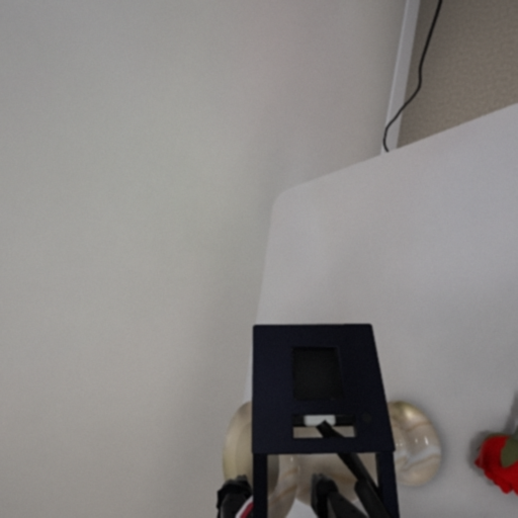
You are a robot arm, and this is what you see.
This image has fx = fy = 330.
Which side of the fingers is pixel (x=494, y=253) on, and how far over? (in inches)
8.6 in right

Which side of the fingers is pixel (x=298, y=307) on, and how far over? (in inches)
2.0 in right

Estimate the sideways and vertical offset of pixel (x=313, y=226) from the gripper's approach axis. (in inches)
3.0 in right, 8.4 in up

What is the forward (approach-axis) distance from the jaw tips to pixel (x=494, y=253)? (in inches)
4.8 in

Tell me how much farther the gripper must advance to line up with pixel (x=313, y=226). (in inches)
12.7 in

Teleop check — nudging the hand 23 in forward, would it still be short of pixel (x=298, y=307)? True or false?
false

